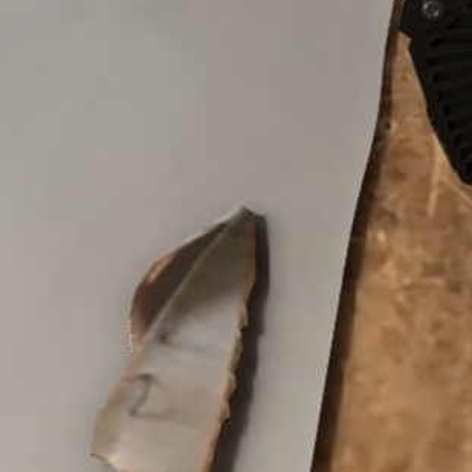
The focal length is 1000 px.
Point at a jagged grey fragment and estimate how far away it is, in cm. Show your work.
Pixel: (168, 382)
Opposite edges: (130, 327), (238, 361)
Size in pixels = sqrt((238 - 130)^2 + (361 - 327)^2) = 113 px
True size ≈ 3.4 cm
Depth = focal length * true size / size in pixels = 1000 * 3.4 / 113 = 30.1 cm
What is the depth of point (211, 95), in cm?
38.3
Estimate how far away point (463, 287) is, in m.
0.317
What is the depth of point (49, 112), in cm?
37.7
